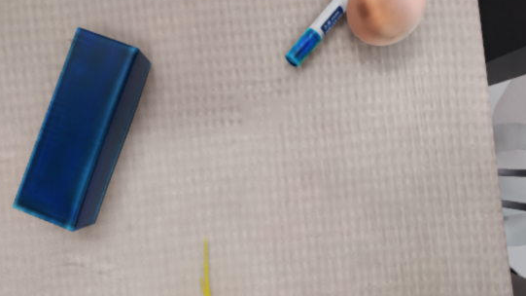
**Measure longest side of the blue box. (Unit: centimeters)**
15.4

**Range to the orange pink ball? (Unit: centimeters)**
26.9

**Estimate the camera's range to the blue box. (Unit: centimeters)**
28.0

